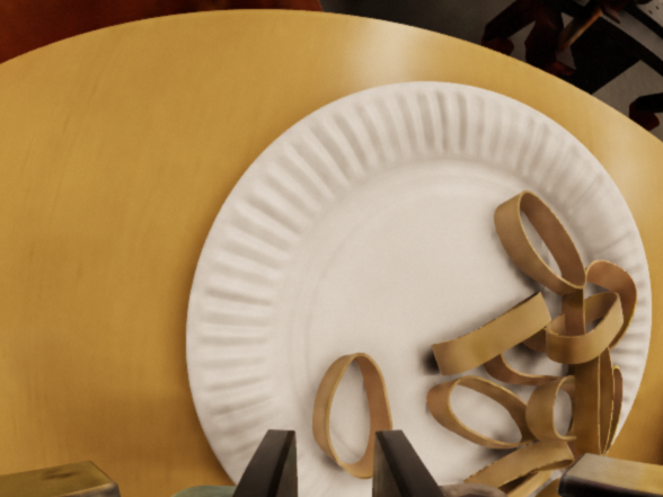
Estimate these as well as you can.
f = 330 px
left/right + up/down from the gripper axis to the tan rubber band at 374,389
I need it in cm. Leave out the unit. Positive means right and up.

[1.6, 0.9]

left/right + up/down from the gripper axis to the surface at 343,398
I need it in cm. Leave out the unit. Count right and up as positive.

[0.4, 0.4]

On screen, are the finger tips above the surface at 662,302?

no

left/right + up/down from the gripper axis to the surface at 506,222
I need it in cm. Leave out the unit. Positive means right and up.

[7.3, 7.6]

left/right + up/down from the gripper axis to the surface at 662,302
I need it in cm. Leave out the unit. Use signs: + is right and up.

[21.0, 4.1]

